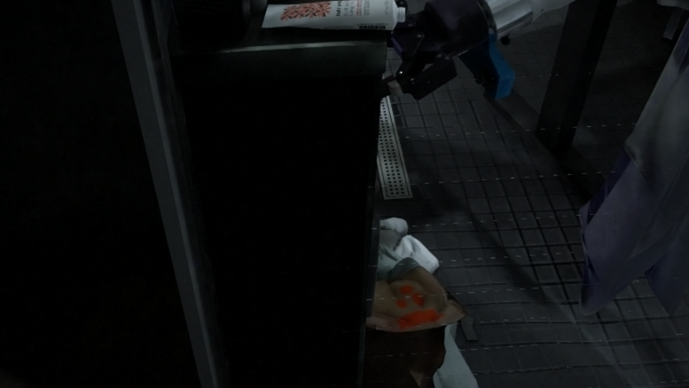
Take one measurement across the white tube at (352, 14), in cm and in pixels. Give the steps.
True span ≈ 13.6 cm
Edges: (265, 14), (405, 14)
Span in the image = 405 - 265 = 140 px
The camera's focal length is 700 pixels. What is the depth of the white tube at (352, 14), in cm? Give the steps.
Depth = focal length × true span / span in the image = 700 × 13.6 / 140 = 68.0 cm
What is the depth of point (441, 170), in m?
1.814
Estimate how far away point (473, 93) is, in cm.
204.3
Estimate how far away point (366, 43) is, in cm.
66.6
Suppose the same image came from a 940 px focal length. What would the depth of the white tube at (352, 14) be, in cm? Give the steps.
Depth = focal length × true span / span in the image = 940 × 13.6 / 140 = 91.3 cm
